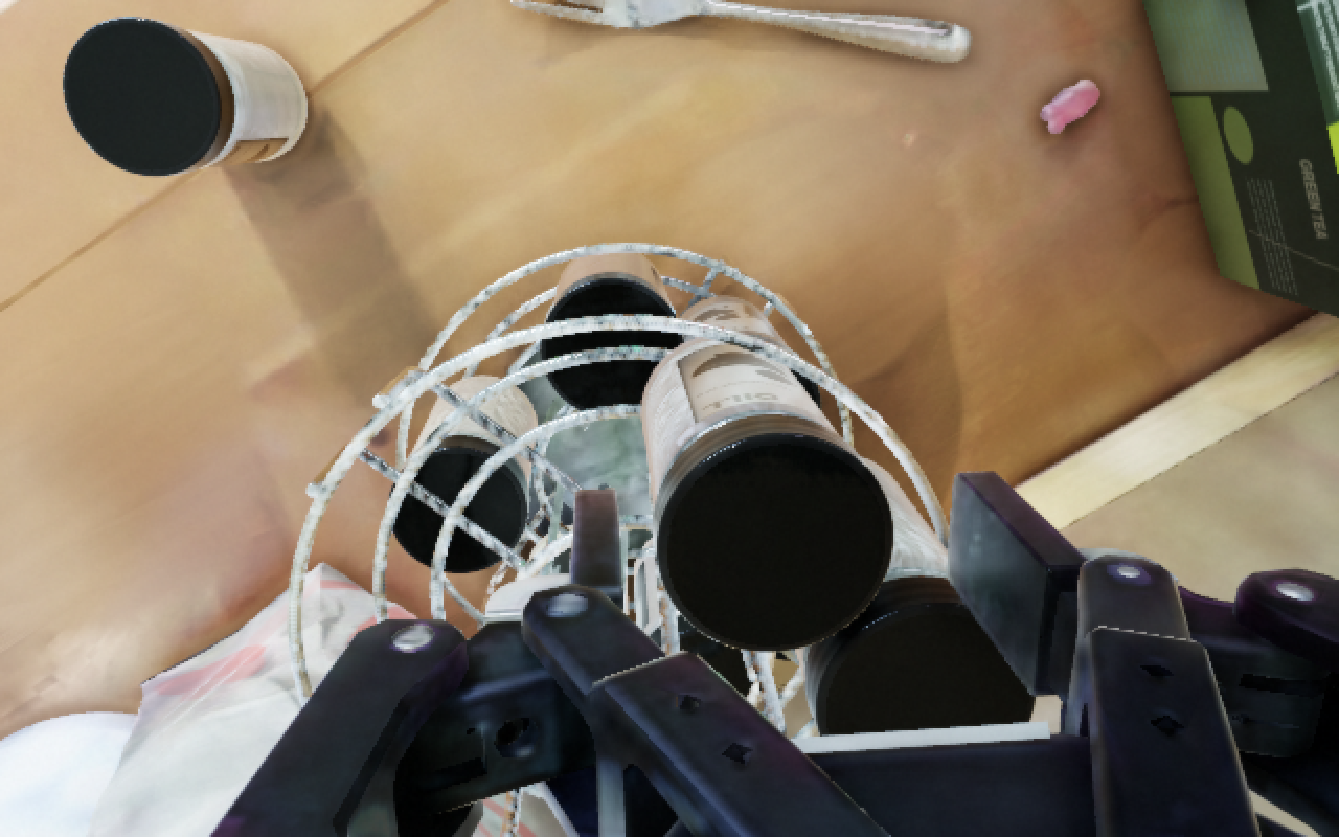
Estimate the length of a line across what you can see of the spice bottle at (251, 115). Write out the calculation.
True size ≈ 4.0 cm
Opposite edges: (244, 42), (256, 160)
Size in the image = √((256 − 244)² + (160 − 42)²) = 119 px
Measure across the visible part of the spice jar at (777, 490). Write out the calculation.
True size ≈ 4.2 cm
Opposite edges: (652, 503), (876, 480)
Size in the image = √((876 − 652)² + (503 − 480)²) = 225 px
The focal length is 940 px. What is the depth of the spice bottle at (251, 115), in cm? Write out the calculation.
Depth = focal length × true size ÷ size in the image = 940 × 4.0 ÷ 119 = 31.6 cm
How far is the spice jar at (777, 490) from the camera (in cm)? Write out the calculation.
Depth = focal length × true size ÷ size in the image = 940 × 4.2 ÷ 225 = 17.5 cm
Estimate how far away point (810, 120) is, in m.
0.378
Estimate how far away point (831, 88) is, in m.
0.375
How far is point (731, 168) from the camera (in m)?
0.382
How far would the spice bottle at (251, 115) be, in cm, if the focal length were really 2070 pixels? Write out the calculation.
Depth = focal length × true size ÷ size in the image = 2070 × 4.0 ÷ 119 = 69.6 cm
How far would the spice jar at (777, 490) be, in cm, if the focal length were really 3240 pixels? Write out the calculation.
Depth = focal length × true size ÷ size in the image = 3240 × 4.2 ÷ 225 = 60.5 cm
